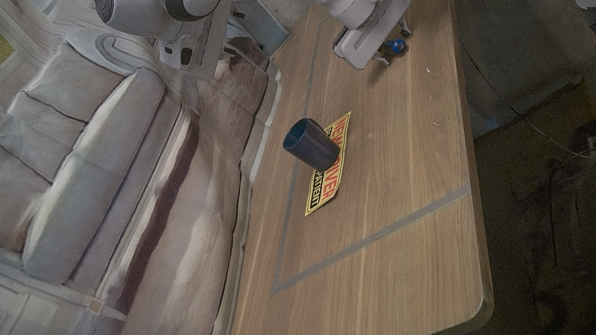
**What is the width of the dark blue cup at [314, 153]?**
12.6 centimetres

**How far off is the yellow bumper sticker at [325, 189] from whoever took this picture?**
119.7 centimetres

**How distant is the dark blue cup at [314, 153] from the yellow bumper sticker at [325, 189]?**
8.0 centimetres

